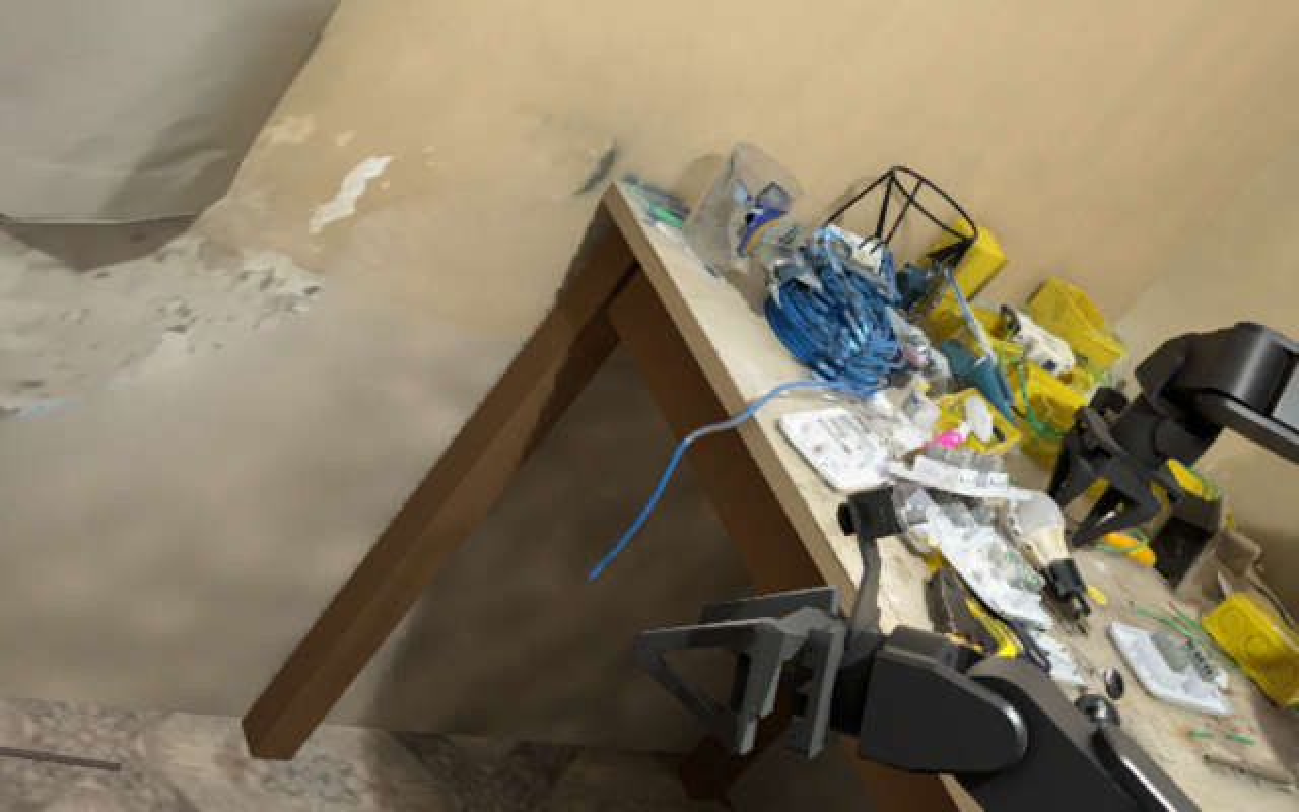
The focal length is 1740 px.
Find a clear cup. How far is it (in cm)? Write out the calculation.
Pixel: (741, 195)
Opposite edges: (706, 263), (775, 160)
Span in the image = sqrt((775 - 706)^2 + (263 - 160)^2) = 124 px
Real span ≈ 11.5 cm
Depth = focal length * real span / span in the image = 1740 * 11.5 / 124 = 161.4 cm
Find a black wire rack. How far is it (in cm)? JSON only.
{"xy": [952, 264], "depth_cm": 164.7}
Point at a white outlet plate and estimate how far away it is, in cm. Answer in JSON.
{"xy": [1153, 664], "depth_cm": 145.1}
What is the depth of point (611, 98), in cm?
149.9
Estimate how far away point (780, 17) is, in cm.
151.1
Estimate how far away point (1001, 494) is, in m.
1.401
